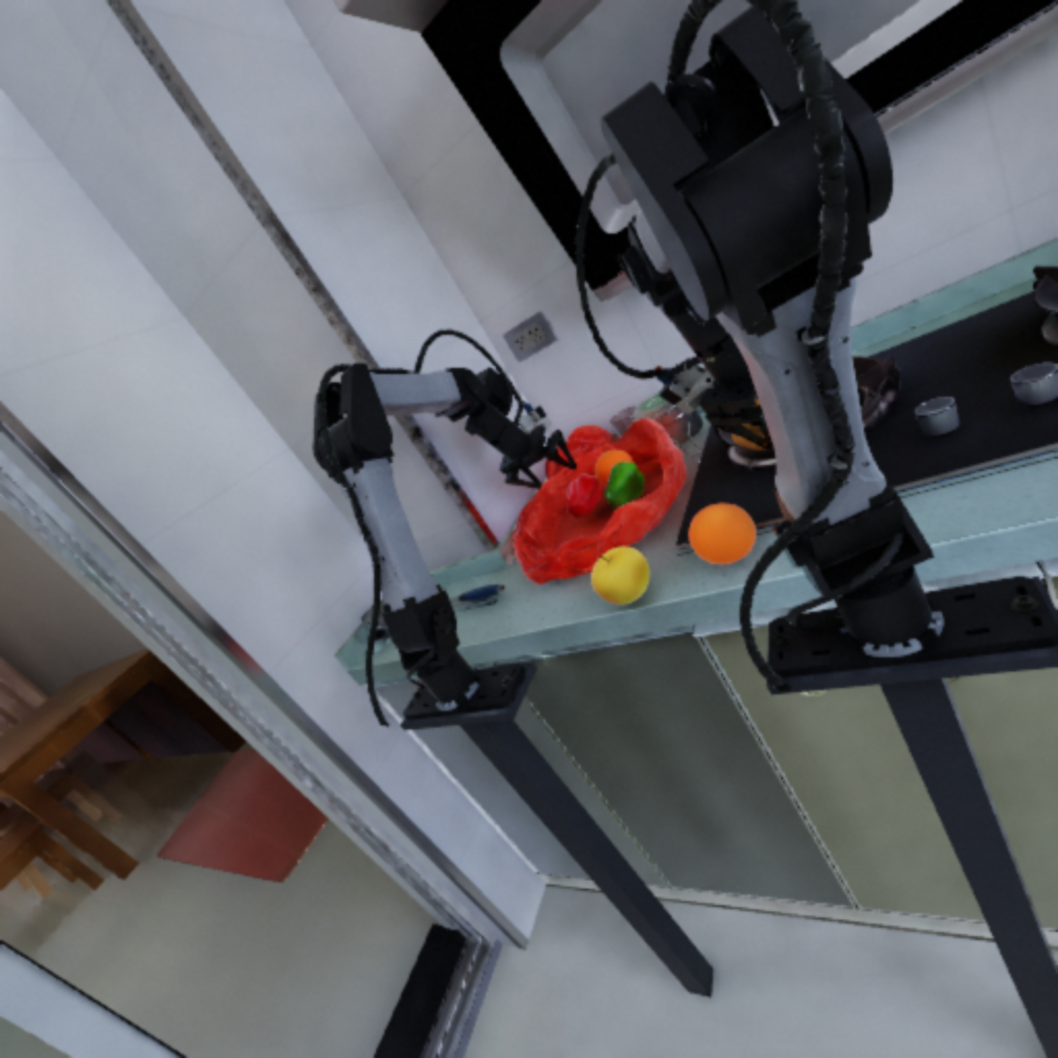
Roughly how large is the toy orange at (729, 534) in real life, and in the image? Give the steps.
True size ≈ 7.8 cm
Opposite edges: (688, 534), (755, 534)
Size in the image = 755 − 688 = 67 px
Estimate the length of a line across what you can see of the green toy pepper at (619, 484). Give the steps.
True size ≈ 7.3 cm
Opposite edges: (605, 492), (642, 473)
Size in the image = √((642 − 605)² + (492 − 473)²) = 42 px
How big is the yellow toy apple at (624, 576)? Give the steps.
True size ≈ 7.4 cm
Opposite edges: (590, 576), (648, 576)
Size in the image = 648 − 590 = 58 px
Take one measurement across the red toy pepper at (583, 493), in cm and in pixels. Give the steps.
True size ≈ 8.4 cm
Opposite edges: (568, 510), (598, 479)
Size in the image = √((598 − 568)² + (510 − 479)²) = 43 px
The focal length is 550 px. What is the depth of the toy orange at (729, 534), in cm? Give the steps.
Depth = focal length × true size ÷ size in the image = 550 × 7.8 ÷ 67 = 64.0 cm
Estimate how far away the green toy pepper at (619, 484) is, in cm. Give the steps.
Depth = focal length × true size ÷ size in the image = 550 × 7.3 ÷ 42 = 95.6 cm
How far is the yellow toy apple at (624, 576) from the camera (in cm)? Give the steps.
Depth = focal length × true size ÷ size in the image = 550 × 7.4 ÷ 58 = 70.2 cm
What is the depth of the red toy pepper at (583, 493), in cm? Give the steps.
Depth = focal length × true size ÷ size in the image = 550 × 8.4 ÷ 43 = 107.4 cm
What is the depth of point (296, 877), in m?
1.92
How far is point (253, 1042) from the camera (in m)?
1.46
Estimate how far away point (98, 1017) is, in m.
0.77
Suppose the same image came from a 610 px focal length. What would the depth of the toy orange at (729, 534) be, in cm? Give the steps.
Depth = focal length × true size ÷ size in the image = 610 × 7.8 ÷ 67 = 71.0 cm
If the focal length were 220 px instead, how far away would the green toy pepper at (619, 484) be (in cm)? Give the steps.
Depth = focal length × true size ÷ size in the image = 220 × 7.3 ÷ 42 = 38.2 cm
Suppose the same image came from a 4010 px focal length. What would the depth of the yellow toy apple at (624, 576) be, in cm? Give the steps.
Depth = focal length × true size ÷ size in the image = 4010 × 7.4 ÷ 58 = 511.6 cm
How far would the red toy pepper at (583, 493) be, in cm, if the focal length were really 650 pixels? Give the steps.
Depth = focal length × true size ÷ size in the image = 650 × 8.4 ÷ 43 = 127.0 cm
